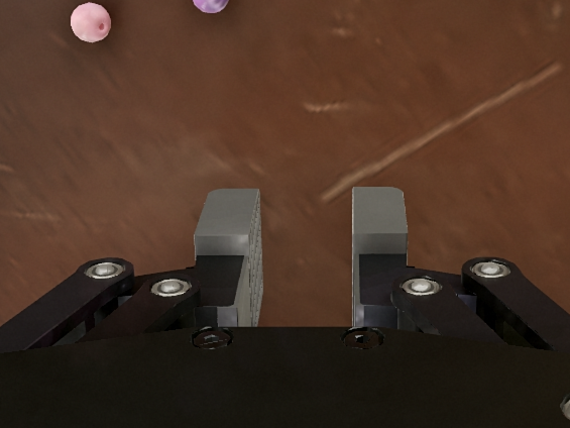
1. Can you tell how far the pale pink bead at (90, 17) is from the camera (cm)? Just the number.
19
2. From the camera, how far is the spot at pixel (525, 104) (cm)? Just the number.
20
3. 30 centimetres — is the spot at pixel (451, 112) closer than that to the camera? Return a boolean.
True
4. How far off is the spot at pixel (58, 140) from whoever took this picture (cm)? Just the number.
20
